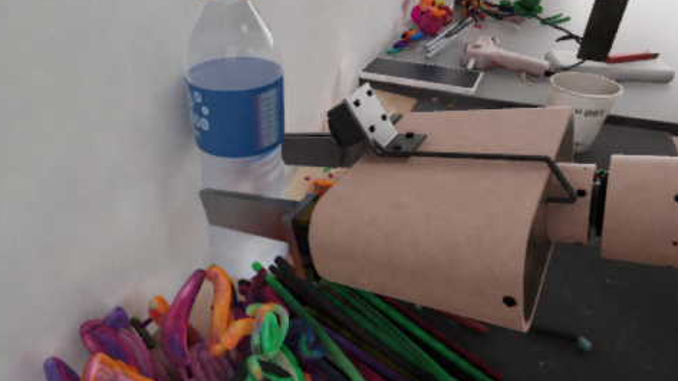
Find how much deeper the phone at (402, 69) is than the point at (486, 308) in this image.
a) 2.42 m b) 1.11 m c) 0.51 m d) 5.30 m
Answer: c
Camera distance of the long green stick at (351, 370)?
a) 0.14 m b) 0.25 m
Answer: b
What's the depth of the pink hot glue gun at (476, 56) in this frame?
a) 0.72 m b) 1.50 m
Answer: a
